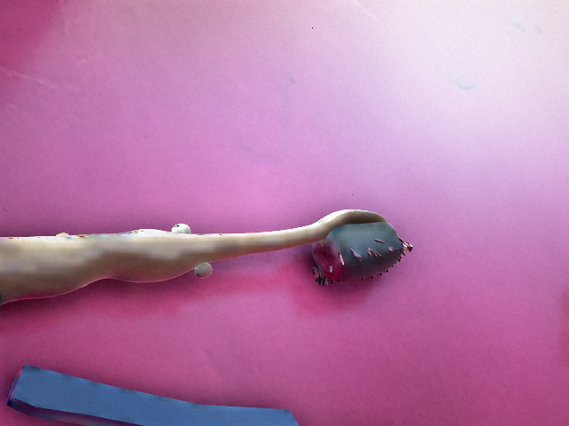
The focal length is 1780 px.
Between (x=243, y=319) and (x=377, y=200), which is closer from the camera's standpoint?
(x=243, y=319)

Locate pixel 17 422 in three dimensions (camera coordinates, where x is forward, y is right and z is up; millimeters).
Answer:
(409, -61, -48)

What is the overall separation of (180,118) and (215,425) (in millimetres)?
111

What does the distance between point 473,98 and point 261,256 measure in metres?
0.138

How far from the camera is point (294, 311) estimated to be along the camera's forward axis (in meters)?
0.484

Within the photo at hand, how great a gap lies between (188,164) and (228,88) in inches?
1.61

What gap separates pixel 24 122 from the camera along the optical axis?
474 millimetres

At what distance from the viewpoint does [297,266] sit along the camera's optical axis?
49.6 centimetres

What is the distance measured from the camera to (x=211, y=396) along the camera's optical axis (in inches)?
17.59

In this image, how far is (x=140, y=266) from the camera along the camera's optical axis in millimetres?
447

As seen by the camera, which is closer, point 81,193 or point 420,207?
point 81,193

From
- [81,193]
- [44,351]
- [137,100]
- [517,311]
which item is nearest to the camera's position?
[44,351]

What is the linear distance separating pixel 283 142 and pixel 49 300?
115 mm

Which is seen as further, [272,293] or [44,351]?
[272,293]

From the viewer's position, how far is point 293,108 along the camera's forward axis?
0.541 m

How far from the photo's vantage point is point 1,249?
1.384ft

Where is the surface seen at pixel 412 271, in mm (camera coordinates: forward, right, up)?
(522, 37, -17)

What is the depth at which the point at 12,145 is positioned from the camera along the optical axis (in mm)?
466

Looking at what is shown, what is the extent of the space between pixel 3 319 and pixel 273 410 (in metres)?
0.071

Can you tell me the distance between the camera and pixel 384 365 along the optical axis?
489 mm

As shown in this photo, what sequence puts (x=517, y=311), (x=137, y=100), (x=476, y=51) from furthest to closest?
(x=476, y=51) > (x=517, y=311) > (x=137, y=100)

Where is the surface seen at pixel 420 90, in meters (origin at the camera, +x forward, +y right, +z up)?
(0.584, 0.045, 0.040)
